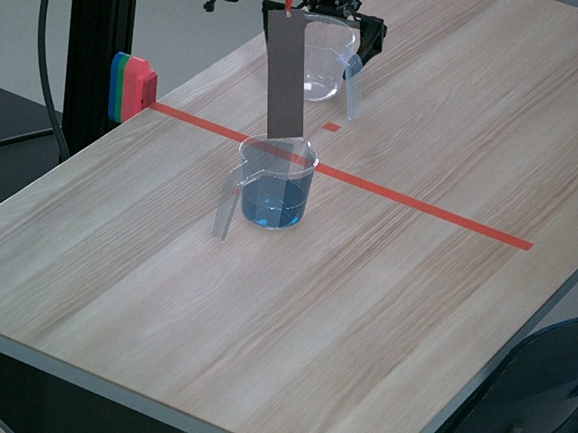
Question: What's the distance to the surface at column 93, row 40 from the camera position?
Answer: roughly 9.5 ft

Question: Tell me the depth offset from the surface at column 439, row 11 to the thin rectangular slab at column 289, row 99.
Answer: roughly -2.0 ft

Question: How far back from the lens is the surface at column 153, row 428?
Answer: roughly 10.7 ft

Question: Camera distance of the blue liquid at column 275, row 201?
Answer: roughly 8.7 ft

